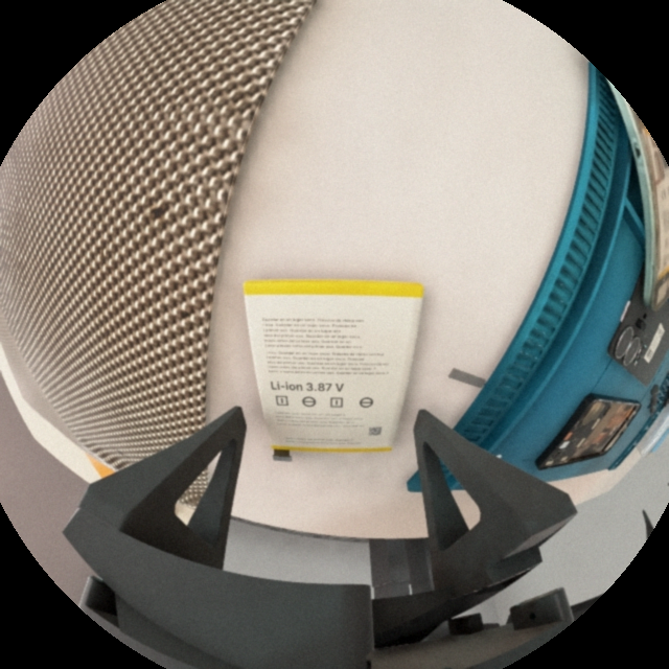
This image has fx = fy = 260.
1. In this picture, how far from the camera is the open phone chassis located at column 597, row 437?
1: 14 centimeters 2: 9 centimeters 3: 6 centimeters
1
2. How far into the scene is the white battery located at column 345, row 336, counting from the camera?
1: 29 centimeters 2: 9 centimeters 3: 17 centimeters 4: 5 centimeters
2
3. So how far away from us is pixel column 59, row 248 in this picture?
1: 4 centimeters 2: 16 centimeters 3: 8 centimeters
3
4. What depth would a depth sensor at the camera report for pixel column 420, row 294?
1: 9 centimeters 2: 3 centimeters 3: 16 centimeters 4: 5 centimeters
1
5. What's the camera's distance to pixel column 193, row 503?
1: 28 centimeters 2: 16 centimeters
2
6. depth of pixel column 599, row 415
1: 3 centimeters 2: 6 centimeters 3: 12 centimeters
3
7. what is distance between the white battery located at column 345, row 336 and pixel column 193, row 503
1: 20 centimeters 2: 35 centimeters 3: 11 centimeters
1
